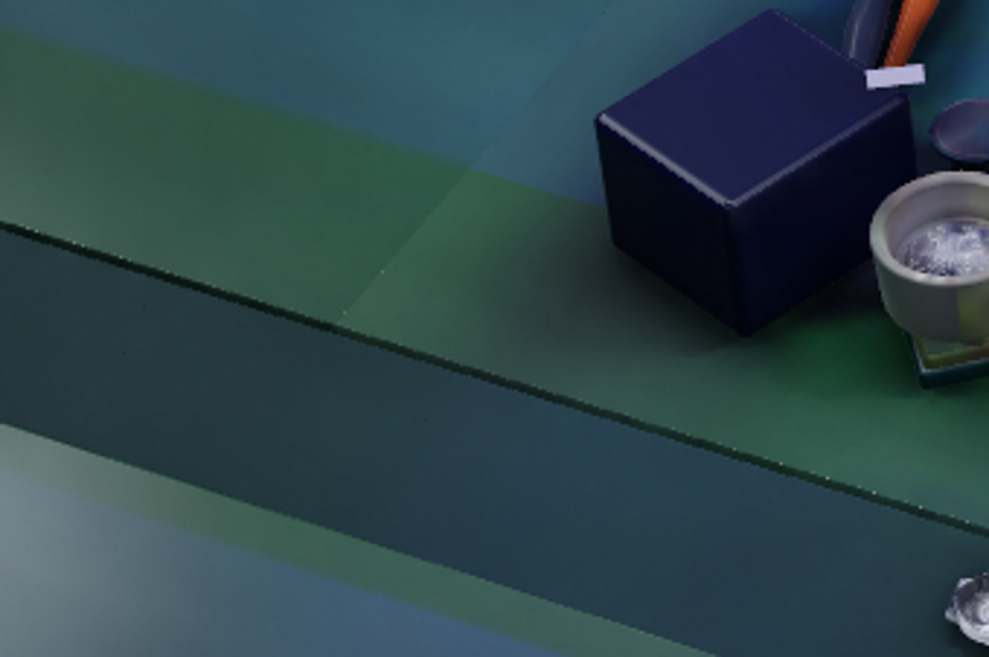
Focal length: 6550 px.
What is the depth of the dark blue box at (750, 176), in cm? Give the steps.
Real size ≈ 18.2 cm
Edge pixels: (626, 255), (921, 68)
Apparent size = √((921 − 626)² + (255 − 68)²) = 349 px
Depth = focal length × real size / apparent size = 6550 × 18.2 / 349 = 341.6 cm
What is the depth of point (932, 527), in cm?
319.9
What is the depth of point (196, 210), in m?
3.425
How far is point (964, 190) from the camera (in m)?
3.296
